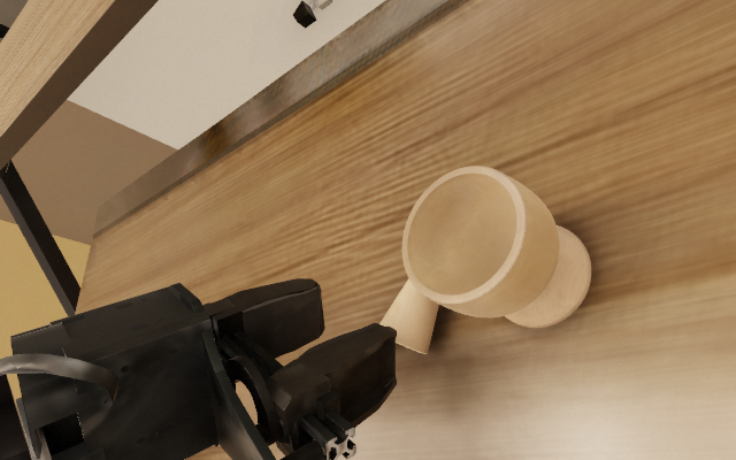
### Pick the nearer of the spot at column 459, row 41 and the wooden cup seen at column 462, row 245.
The wooden cup seen at column 462, row 245

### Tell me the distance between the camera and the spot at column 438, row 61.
Approx. 291 millimeters

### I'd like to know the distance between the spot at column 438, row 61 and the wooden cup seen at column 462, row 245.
Approx. 133 millimeters

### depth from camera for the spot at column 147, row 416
Approx. 151 millimeters

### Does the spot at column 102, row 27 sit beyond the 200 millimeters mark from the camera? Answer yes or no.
Yes

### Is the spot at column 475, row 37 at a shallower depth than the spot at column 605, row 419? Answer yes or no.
No

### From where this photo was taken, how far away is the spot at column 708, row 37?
Approx. 196 millimeters

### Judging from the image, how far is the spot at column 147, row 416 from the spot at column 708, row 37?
Approx. 229 millimeters

